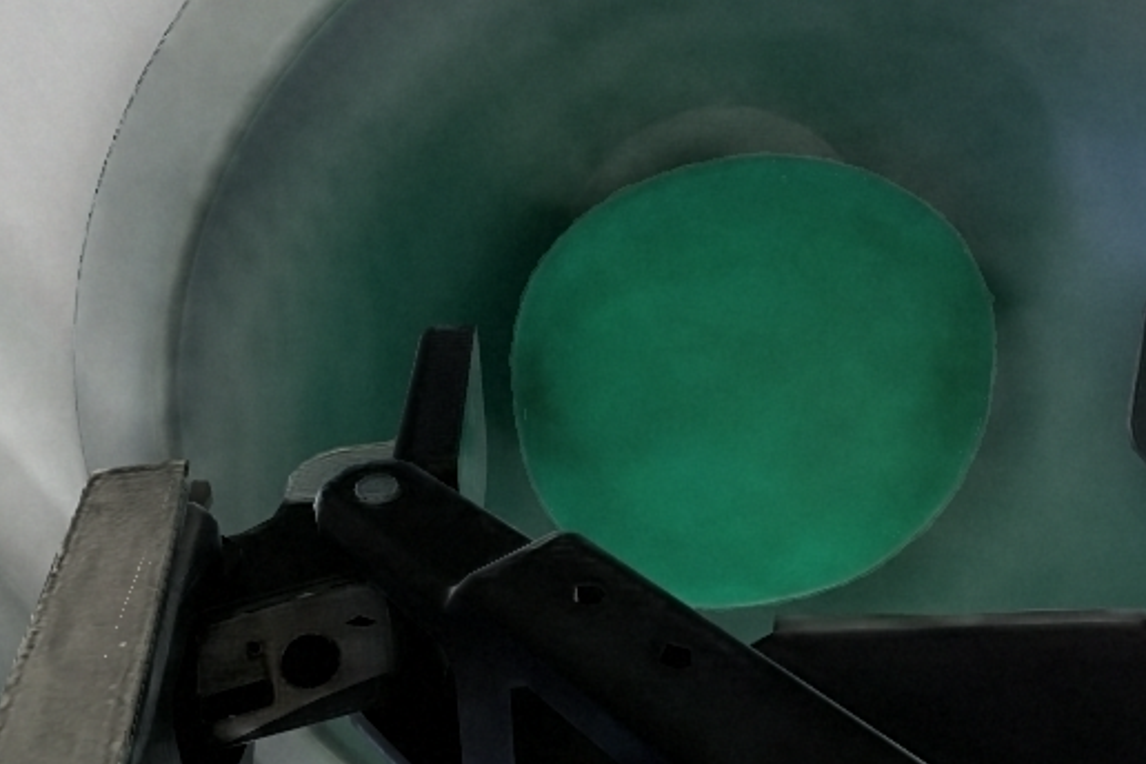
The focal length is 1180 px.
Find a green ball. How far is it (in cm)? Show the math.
Position in the image: (696, 447)
Edge pixels: (513, 409), (997, 351)
Size in pixels = sqrt((997 - 513)**2 + (409 - 351)**2) = 487 px
Actual size ~ 6.3 cm
Distance from the camera = focal length * actual size / size in pixels = 1180 * 6.3 / 487 = 15.3 cm
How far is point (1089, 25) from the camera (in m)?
0.151
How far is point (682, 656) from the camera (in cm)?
8.3
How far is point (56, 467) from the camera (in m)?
0.141
